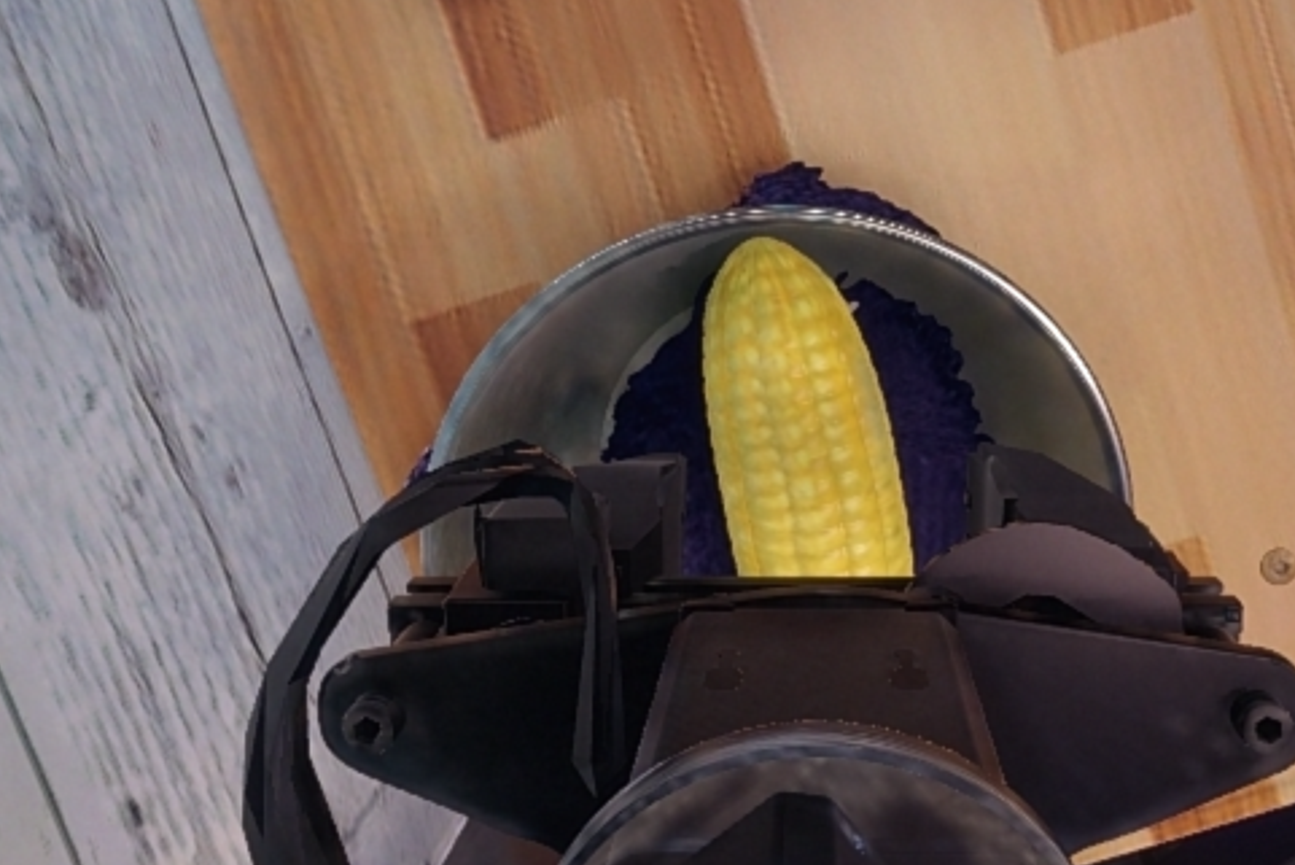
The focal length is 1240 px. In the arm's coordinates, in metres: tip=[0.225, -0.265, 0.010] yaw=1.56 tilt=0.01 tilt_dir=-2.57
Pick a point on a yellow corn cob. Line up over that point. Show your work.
Yellow corn cob: at (776, 427)
Going straight down, the gripper lands at: (816, 472)
Error right in the image ≈ -0.007 m
Error up in the image ≈ 0.008 m
Image right, in the arm's axes = (cos(yaw), sin(yaw)) = (cos(1.56), sin(1.56)) = (0.011, 1.000)
Image up, in the arm's axes = (-sin(yaw), cos(yaw)) = (-1.000, 0.011)
Move = error right · image right + error up · image up = -0.007 · (0.011, 1.000) + 0.008 · (-1.000, 0.011) = (-0.008, -0.007) m
New position = tip + move = (0.225, -0.265) + (-0.008, -0.007) = (0.217, -0.272) m
Length of the move = √((-0.008)² + (-0.007)²) = 0.011 m
Lined up before the move (within 0.02 m)? 0.011 < 0.02, so yes
